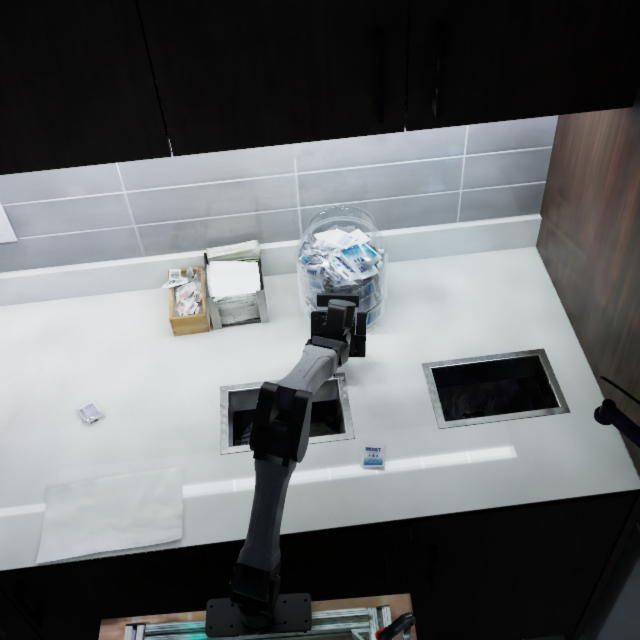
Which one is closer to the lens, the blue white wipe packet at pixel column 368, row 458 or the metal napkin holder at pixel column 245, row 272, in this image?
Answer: The blue white wipe packet
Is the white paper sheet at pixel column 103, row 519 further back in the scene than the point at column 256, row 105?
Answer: Yes
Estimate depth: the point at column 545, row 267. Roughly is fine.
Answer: 2.0 m
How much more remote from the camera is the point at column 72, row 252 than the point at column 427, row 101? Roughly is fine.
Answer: 0.6 m
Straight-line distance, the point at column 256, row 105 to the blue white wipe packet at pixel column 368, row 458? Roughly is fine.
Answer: 0.8 m
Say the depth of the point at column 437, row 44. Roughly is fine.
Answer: 1.3 m
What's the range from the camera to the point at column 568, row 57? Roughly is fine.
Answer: 1.3 m
